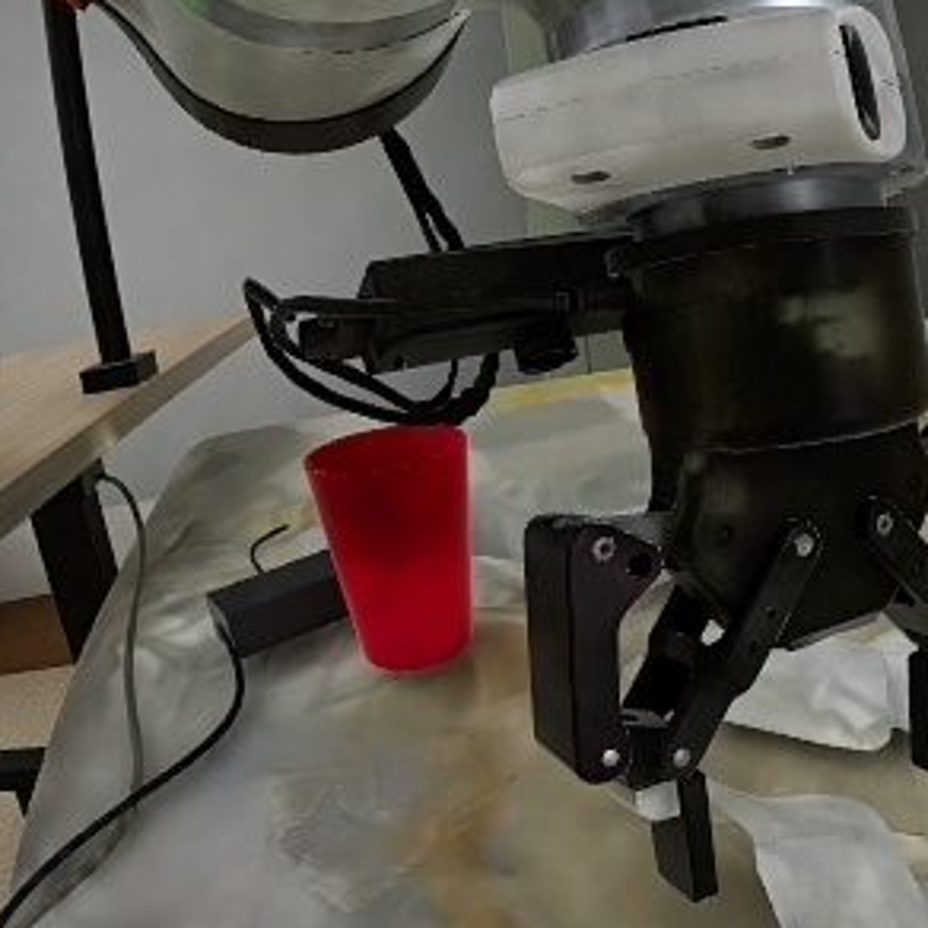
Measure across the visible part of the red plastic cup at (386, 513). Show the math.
Real span: about 12.3 cm
Opposite edges: (384, 425), (391, 670)
Apparent span = sqrt((391 - 384)^2 + (670 - 425)^2) = 245 px
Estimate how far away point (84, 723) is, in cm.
50.3
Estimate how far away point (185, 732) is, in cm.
47.2
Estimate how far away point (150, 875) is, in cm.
37.2
